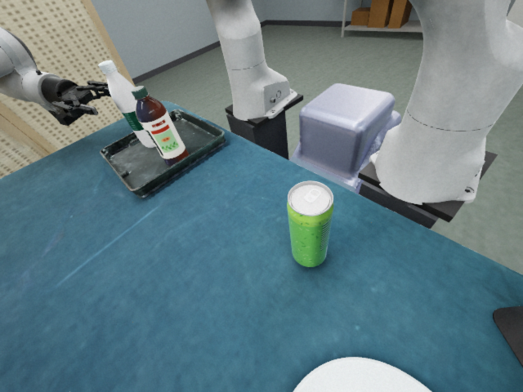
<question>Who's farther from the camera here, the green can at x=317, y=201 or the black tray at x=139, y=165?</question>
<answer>black tray</answer>
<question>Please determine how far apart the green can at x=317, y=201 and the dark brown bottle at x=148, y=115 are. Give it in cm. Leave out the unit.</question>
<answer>42.3</answer>
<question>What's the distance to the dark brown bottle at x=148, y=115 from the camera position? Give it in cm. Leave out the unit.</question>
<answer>47.5</answer>
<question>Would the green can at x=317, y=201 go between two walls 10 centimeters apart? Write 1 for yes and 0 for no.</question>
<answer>1</answer>
